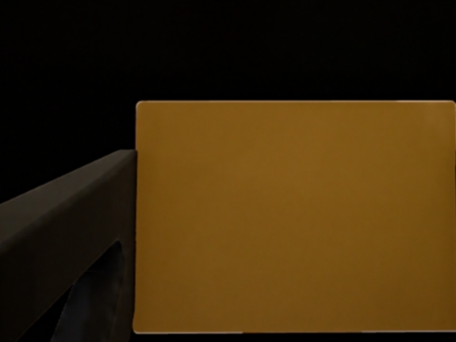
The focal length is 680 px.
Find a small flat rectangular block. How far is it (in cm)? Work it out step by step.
Pixel: (235, 224)
Edges: (136, 217), (455, 217)
Span in pixels = 455 - 136 = 319 px
True span ≈ 4.7 cm
Distance from the camera = focal length · true span / span in pixels = 680 · 4.7 / 319 = 10.0 cm
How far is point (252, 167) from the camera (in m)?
0.10
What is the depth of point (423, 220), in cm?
10.0
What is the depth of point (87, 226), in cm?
7.8
